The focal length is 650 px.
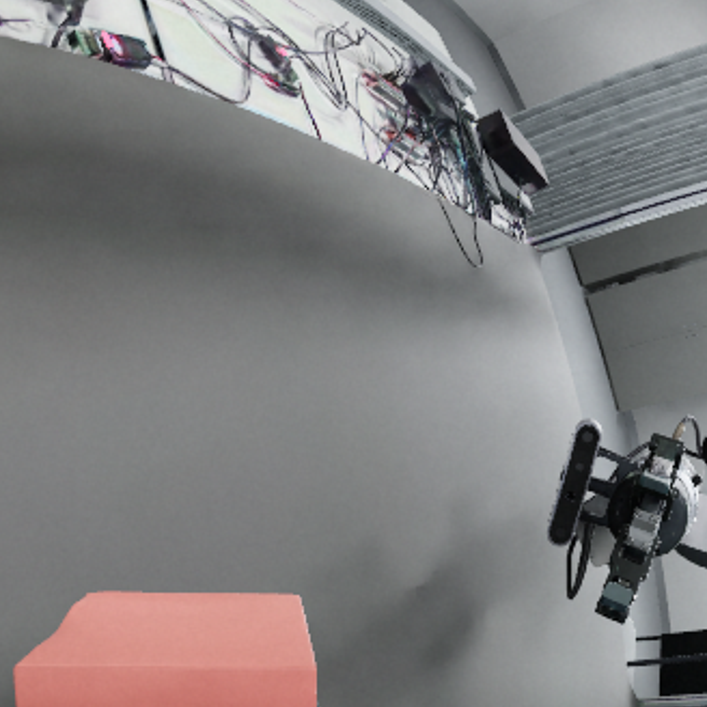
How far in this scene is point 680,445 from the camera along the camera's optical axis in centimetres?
44.7

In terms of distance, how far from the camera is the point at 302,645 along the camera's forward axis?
4.77 inches

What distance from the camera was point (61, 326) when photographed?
403 millimetres

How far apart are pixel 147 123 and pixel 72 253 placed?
184mm

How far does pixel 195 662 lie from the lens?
0.353 feet

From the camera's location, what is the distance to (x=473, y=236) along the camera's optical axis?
1.207 m

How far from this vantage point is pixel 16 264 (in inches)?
15.35

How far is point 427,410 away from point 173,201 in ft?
1.349

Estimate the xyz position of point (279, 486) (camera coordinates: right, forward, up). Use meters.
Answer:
(-0.062, 0.528, -0.110)

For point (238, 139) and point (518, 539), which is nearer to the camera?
point (238, 139)

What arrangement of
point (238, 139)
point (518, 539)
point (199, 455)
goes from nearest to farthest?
point (199, 455) < point (238, 139) < point (518, 539)

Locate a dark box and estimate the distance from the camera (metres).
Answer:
(524, 164), 1.462 metres

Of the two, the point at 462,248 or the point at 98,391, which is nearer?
the point at 98,391

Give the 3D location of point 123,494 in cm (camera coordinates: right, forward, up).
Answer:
(-15.0, 39.8, -8.9)

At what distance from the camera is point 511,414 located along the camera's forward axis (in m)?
1.072

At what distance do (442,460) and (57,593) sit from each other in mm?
549

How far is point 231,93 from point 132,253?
0.316 meters

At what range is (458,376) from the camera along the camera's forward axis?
92.1 cm
